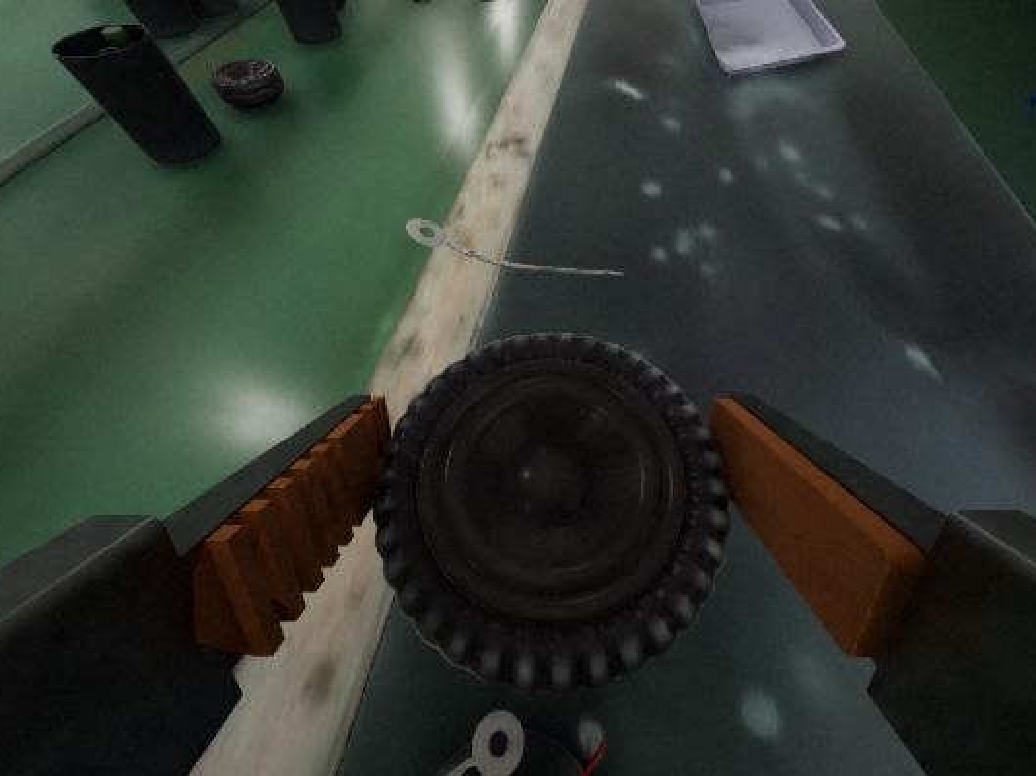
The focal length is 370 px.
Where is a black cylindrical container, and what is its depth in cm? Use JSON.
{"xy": [168, 129], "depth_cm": 29.7}
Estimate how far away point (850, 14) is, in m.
0.413
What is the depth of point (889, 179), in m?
0.262
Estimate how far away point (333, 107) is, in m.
0.367
